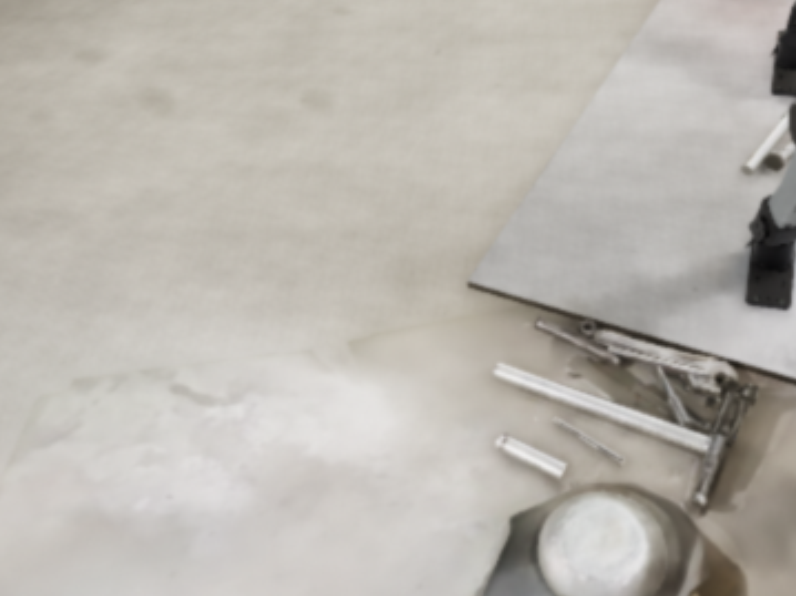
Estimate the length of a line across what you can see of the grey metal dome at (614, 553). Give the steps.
Actual span: about 16.5 cm
Edge pixels: (538, 553), (666, 553)
Span in pixels = 666 - 538 = 128 px
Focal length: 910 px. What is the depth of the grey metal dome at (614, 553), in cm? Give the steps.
Depth = focal length * actual span / span in pixels = 910 * 16.5 / 128 = 117.3 cm
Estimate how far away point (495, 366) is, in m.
1.44
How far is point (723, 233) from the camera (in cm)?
156.7
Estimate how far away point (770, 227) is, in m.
1.39
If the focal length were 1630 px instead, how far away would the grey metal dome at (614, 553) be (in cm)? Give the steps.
Depth = focal length * actual span / span in pixels = 1630 * 16.5 / 128 = 210.1 cm
